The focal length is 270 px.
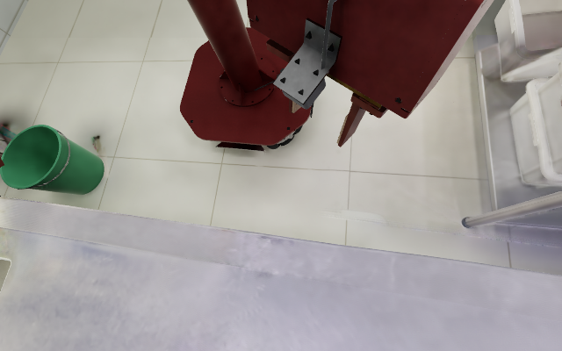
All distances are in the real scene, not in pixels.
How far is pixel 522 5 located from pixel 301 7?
4.485ft

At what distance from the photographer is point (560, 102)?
2.421ft

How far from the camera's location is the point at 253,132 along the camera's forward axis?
3.463 ft

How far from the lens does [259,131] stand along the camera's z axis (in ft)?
3.453

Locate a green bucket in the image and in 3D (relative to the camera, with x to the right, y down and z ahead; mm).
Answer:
(43, 146), at (-1138, -137, 1280)

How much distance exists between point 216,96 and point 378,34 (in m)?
1.073

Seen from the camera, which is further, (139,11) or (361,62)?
(139,11)

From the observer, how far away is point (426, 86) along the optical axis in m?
0.146

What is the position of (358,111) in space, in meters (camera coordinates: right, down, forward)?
(0.061, -0.050, 0.209)

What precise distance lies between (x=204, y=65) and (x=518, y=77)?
1.239 meters

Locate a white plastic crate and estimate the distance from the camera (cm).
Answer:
[529,157], 86.2 cm

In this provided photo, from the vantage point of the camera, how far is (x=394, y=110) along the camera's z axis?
0.561ft

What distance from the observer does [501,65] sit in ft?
3.311

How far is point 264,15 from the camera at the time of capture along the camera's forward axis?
193mm

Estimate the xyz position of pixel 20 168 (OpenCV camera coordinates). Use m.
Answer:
(-1.182, -0.030, 1.213)

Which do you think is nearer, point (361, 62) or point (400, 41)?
point (400, 41)

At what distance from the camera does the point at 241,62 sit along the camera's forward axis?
3.086ft

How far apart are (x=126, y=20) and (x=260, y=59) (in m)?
1.151

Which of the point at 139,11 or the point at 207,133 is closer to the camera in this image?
the point at 207,133
